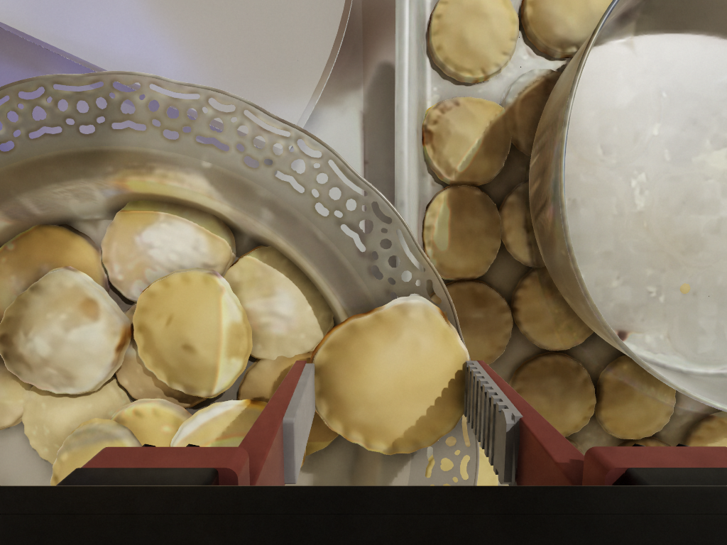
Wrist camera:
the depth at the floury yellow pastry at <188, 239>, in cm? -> 16.6
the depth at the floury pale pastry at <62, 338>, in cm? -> 15.9
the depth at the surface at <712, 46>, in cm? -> 22.6
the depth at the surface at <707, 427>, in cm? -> 25.0
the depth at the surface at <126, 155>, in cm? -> 15.2
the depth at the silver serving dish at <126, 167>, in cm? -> 15.2
